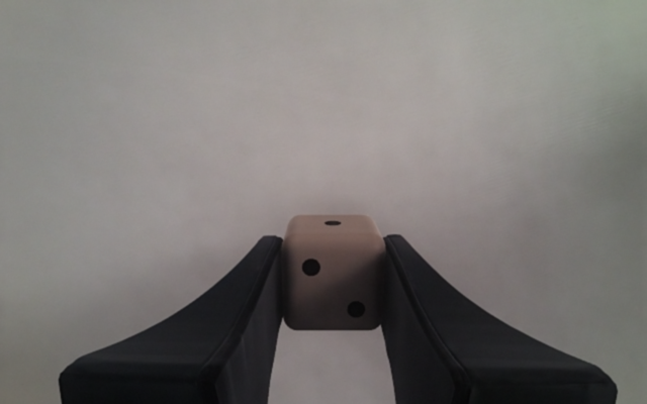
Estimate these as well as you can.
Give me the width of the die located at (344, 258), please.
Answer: 2.9 cm
